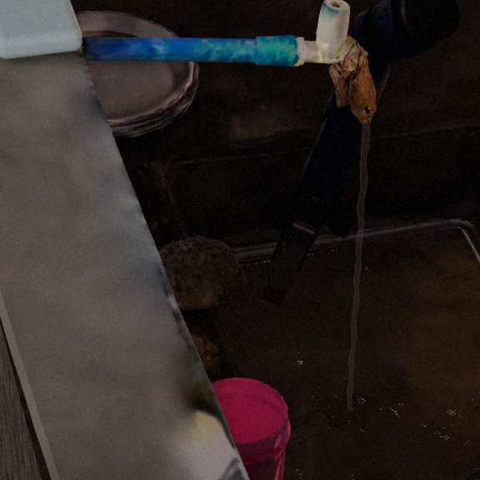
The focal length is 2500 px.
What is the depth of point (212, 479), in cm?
173.6
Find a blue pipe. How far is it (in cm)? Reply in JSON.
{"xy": [243, 49], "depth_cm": 225.0}
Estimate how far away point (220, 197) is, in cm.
274.6
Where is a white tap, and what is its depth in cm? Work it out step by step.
Location: (339, 16)
Endpoints: (318, 18), (348, 24)
Span in pixels = √((348 − 318)² + (24 − 18)²) = 31 px
Real span ≈ 2.7 cm
Distance = focal length × real span ÷ span in pixels = 2500 × 2.7 ÷ 31 = 217.7 cm
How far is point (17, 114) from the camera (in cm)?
211.0
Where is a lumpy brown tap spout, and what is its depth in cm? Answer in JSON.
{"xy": [350, 50], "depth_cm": 226.6}
